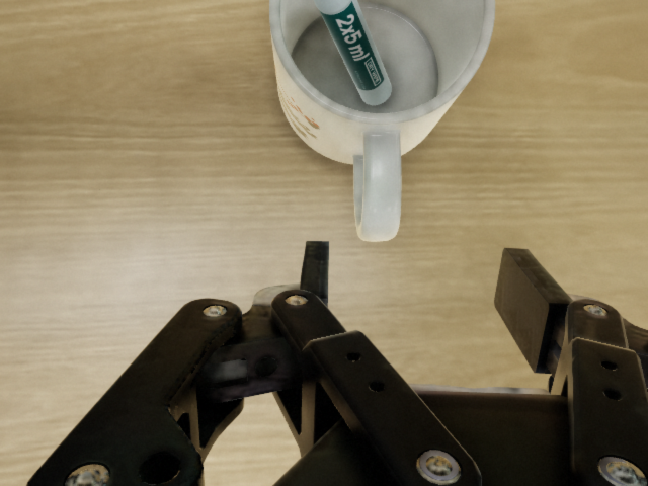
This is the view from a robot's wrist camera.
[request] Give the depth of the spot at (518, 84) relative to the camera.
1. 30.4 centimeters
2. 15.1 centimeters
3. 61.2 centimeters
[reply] 1
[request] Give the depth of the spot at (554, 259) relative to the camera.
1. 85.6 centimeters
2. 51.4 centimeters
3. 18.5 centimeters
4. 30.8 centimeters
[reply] 4
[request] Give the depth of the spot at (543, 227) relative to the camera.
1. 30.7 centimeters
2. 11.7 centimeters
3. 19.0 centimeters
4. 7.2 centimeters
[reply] 1
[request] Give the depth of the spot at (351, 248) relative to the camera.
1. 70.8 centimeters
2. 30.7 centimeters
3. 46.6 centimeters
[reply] 2
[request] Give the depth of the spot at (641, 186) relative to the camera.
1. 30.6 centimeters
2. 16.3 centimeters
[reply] 1
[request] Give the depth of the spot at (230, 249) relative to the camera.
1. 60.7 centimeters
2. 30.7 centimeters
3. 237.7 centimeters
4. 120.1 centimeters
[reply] 2
